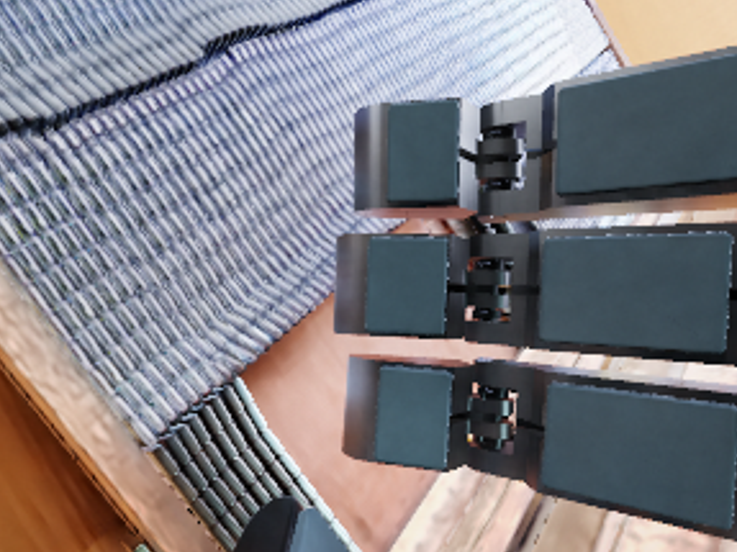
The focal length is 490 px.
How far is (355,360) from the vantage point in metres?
0.118

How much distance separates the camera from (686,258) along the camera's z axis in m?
0.103

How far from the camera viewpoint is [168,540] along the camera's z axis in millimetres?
103

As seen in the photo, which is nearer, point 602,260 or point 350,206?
point 602,260

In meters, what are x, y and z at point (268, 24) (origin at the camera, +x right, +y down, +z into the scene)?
(-0.036, -0.087, 0.171)

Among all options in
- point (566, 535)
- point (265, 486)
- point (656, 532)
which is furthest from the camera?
point (566, 535)

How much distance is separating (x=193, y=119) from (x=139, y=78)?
0.060 feet

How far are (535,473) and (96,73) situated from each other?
148mm

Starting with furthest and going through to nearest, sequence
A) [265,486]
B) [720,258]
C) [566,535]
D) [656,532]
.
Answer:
[566,535] → [656,532] → [265,486] → [720,258]

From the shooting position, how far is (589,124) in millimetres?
110

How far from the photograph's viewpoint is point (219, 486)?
118 mm

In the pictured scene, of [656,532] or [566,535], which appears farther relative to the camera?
[566,535]

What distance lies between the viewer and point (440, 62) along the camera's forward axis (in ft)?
0.762

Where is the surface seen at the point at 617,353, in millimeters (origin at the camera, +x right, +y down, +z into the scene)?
(48, 16, 109)

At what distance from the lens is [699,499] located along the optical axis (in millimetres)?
99

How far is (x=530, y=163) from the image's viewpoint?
0.121m

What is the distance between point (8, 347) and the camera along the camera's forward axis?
0.093 m

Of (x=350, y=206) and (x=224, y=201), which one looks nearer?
(x=224, y=201)

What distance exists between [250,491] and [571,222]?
206 mm

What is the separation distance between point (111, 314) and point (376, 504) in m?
0.111

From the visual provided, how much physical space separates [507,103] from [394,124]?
2.7 centimetres

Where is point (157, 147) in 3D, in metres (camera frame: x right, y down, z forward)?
(-0.061, -0.037, 0.133)

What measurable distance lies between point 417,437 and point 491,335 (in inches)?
1.20
